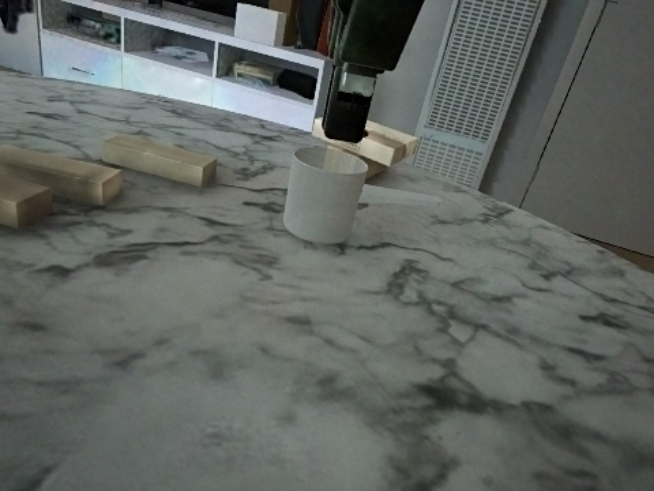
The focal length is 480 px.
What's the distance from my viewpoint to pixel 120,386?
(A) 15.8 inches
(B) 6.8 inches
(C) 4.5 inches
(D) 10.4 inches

(B) 6.8 inches

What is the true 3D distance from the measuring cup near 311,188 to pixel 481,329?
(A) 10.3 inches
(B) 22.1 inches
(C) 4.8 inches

(C) 4.8 inches

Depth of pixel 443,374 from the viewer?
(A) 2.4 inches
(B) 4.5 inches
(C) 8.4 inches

(C) 8.4 inches

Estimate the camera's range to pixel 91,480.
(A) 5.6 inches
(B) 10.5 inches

(A) 5.6 inches

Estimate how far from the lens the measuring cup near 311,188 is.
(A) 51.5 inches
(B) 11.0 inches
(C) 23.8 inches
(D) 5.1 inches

(B) 11.0 inches

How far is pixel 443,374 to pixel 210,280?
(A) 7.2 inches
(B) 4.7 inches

(B) 4.7 inches

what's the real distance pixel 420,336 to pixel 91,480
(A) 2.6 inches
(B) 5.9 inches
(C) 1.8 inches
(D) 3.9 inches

(B) 5.9 inches

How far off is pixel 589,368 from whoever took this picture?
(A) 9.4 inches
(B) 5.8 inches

(A) 9.4 inches

